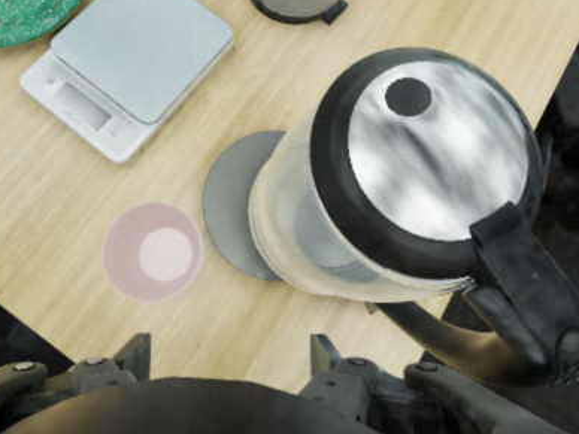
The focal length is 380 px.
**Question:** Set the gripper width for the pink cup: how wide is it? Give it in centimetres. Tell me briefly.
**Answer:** Around 7.8 centimeters, I'd say.

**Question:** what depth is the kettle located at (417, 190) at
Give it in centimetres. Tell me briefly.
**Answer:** Somewhere near 17.6 centimeters.

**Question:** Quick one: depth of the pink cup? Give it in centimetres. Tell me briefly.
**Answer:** 37.1 centimeters, roughly.

